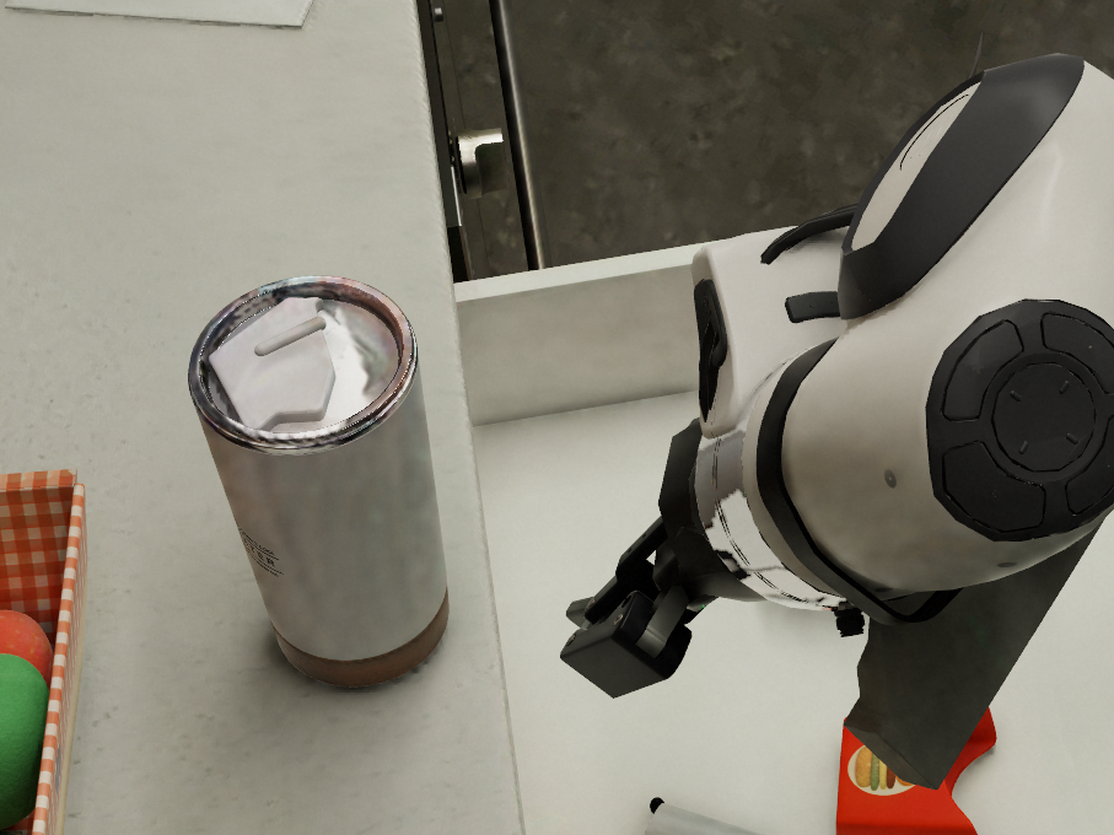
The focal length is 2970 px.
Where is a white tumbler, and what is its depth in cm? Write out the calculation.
Position in the image: (305, 507)
Edge pixels: (240, 535), (435, 493)
Size in the image = sqrt((435 - 240)**2 + (535 - 493)**2) = 199 px
Physical size ~ 7.9 cm
Depth = focal length * physical size / size in the image = 2970 * 7.9 / 199 = 117.9 cm
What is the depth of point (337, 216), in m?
1.415
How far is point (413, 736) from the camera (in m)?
1.209
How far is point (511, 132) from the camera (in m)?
1.870
